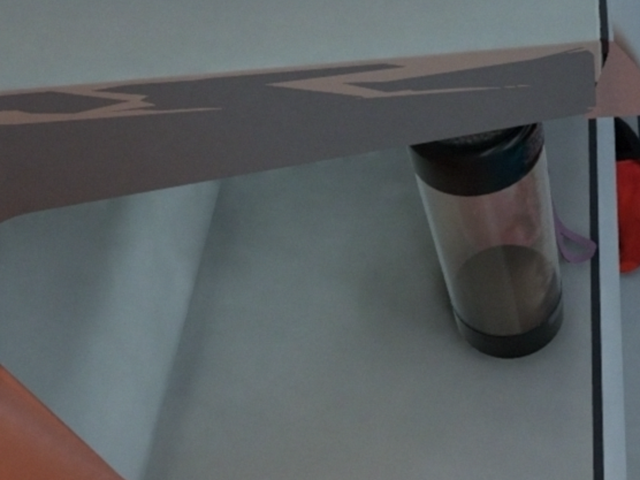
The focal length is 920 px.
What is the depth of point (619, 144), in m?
1.383
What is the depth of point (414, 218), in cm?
70.7
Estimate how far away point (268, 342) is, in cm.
66.7
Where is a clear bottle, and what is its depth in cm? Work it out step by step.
Position in the image: (487, 234)
Edge pixels: (443, 271), (555, 246)
Span in pixels = √((555 - 443)² + (271 - 246)²) = 115 px
Real span ≈ 6.9 cm
Distance from the camera = focal length · real span / span in pixels = 920 · 6.9 / 115 = 55.2 cm
